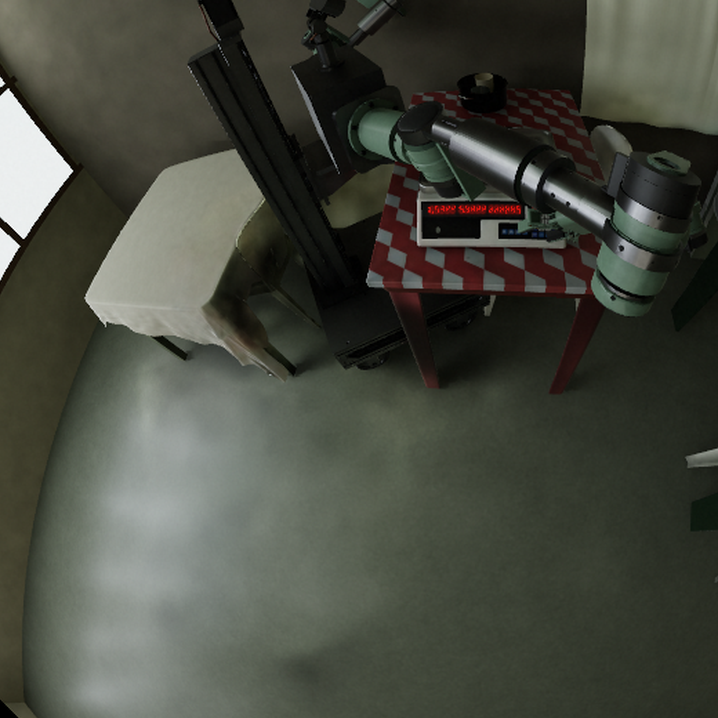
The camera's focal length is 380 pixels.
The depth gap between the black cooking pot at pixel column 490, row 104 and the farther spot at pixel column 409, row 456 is 1.4 feet.
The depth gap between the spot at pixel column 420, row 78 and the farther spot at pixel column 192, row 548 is 0.9 feet.
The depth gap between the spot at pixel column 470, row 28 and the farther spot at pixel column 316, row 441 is 2.0 feet.
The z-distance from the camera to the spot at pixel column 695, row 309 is 3.4 feet.
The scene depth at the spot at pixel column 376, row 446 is 4.8 feet.
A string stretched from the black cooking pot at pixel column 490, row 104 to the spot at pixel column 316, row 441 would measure 4.6 feet.
